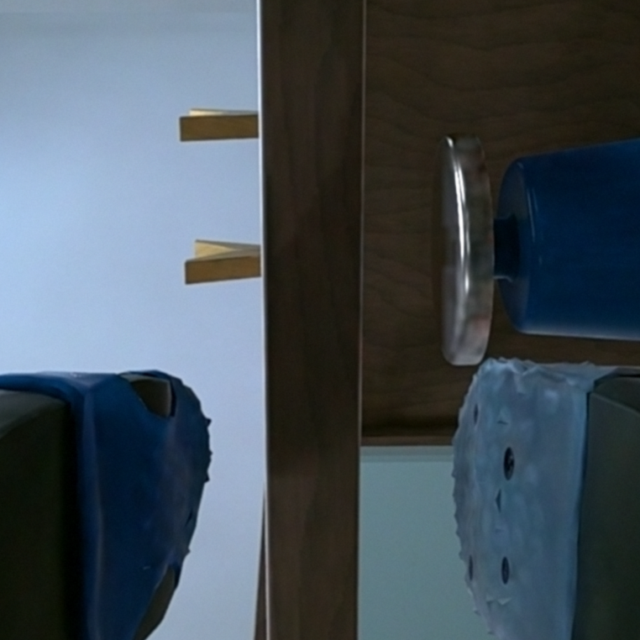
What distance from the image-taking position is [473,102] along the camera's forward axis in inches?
10.21

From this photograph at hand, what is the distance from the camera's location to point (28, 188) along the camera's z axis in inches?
73.09

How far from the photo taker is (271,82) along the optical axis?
0.340ft

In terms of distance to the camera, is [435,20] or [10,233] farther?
[10,233]

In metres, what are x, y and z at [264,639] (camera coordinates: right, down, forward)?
(-0.009, 0.055, 0.173)

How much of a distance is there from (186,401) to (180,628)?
1068 mm

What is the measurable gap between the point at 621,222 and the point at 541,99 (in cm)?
8.3

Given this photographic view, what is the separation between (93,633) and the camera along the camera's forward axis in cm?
8.8

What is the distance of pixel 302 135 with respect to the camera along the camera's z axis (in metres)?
0.105

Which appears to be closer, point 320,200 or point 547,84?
point 320,200

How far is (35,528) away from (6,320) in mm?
1531

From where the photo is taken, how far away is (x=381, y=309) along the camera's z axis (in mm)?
274

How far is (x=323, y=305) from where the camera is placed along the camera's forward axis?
0.362ft

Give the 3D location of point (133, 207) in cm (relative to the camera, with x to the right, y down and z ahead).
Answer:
(-33.7, -20.2, 180.6)

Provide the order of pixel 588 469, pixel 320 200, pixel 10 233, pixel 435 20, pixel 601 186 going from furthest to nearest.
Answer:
pixel 10 233 > pixel 435 20 > pixel 601 186 > pixel 320 200 > pixel 588 469

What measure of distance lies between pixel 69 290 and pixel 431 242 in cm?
144.7

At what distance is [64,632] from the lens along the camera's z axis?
0.087 m
